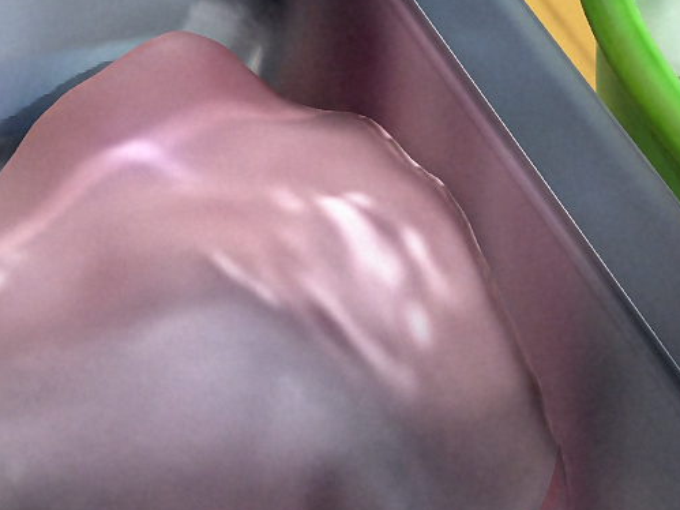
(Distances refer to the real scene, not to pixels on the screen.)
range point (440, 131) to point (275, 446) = 0.092 meters
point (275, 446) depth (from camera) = 0.383 meters
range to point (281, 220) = 0.419 meters
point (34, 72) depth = 0.478 meters
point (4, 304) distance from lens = 0.401 meters
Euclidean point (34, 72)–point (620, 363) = 0.176 meters
